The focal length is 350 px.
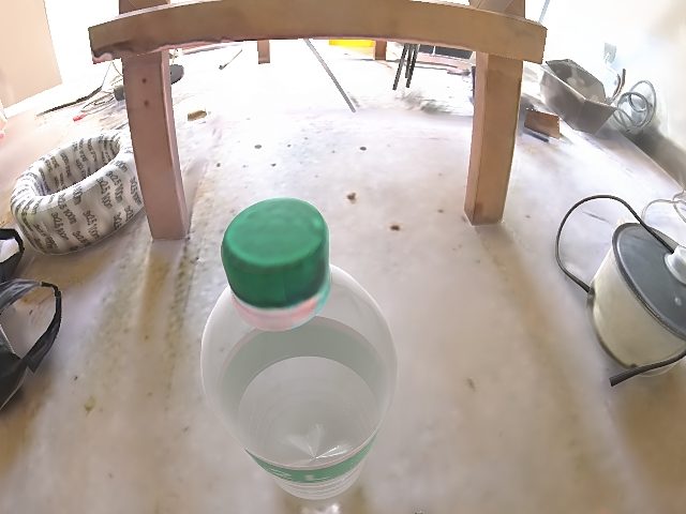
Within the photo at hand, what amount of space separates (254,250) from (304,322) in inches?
1.04

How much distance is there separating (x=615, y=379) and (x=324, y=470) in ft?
1.170

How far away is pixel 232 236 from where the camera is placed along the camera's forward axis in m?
0.090

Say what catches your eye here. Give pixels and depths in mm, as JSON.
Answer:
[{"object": "clear water bottle", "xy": [333, 380], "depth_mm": 104}, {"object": "black plastic bag", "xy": [14, 364], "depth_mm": 261}, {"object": "cream cylindrical appliance", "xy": [623, 331], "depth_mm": 314}, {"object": "wooden trestle", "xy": [146, 108], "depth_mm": 372}]

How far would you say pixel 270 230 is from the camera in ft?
0.298

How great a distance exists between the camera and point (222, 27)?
300mm

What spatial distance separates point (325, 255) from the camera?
9.0cm

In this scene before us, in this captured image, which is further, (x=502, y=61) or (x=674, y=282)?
(x=502, y=61)

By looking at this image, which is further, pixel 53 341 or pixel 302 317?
pixel 53 341

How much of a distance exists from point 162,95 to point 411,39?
309mm

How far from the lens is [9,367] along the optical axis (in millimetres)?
255

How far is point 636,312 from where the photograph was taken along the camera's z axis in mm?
292

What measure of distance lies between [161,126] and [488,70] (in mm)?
434

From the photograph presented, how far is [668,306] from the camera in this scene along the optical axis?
0.257 meters

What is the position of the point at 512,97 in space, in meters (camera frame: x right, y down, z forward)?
(0.234, -0.219, 0.402)

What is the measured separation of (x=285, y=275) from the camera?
8.2 cm

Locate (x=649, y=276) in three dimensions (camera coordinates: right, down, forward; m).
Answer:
(0.348, 0.023, 0.285)

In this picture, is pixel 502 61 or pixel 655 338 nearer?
pixel 655 338
